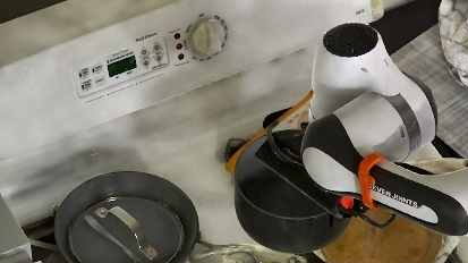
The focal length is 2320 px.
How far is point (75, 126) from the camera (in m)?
3.359
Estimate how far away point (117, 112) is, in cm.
338.3
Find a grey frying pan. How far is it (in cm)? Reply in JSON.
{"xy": [102, 191], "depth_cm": 339.0}
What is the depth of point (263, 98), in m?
3.581
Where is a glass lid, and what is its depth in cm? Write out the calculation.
Location: (117, 244)
Opposite edges: (67, 238), (183, 238)
Apparent span = 183 - 67 = 116 px
Physical span ≈ 16.5 cm
Depth = focal length × physical span / apparent span = 2320 × 16.5 / 116 = 330.0 cm
